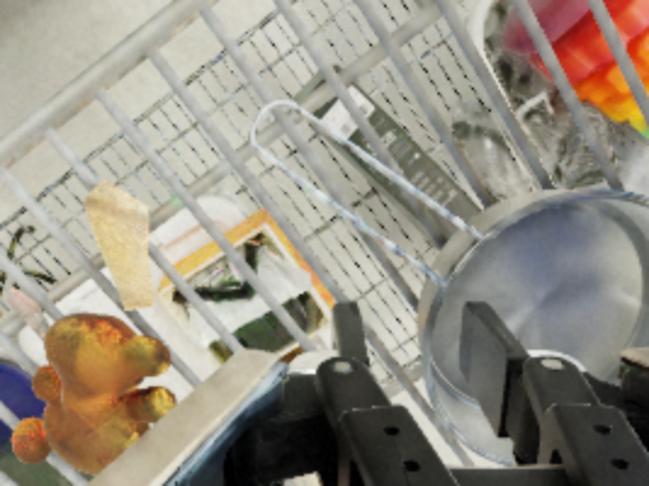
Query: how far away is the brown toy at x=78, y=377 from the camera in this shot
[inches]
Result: Somewhere near 6.8 inches.
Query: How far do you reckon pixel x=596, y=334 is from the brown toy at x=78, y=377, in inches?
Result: They're about 7.1 inches apart.
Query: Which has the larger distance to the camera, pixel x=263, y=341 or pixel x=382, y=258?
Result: Pixel x=263, y=341, it's more distant.
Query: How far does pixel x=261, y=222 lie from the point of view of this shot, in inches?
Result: Somewhere near 22.6 inches.
